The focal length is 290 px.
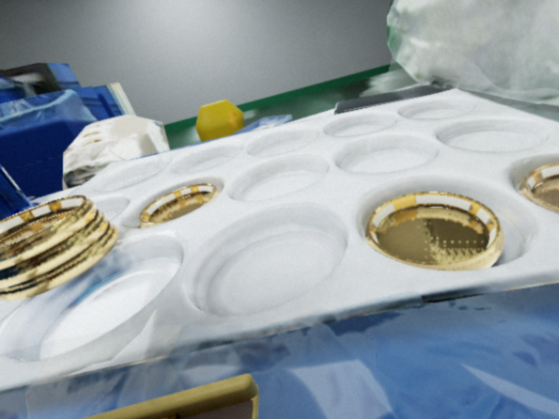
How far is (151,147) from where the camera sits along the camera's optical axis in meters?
1.106

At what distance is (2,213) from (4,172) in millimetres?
44

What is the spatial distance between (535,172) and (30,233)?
30.7 centimetres

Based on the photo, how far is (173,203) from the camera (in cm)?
28.6

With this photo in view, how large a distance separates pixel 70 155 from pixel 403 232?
3.893ft

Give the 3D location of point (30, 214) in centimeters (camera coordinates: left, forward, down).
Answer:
(15.6, 21.9, 0.1)

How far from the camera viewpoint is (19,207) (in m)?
0.376

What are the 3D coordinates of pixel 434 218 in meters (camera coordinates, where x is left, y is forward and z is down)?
(-0.093, 0.152, 0.004)

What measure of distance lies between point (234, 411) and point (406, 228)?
0.135 m

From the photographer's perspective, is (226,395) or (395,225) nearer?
(226,395)

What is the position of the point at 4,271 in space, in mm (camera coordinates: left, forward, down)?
(133, 173, 30)

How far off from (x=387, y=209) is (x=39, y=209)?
0.228 metres

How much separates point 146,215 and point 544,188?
29.0 cm

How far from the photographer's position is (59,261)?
180mm

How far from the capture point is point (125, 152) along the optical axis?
41.75 inches

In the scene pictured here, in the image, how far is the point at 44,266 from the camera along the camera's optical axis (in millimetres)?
176

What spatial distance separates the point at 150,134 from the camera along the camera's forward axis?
1.100m

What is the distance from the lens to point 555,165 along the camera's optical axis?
5.64 inches

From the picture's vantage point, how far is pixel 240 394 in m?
0.048
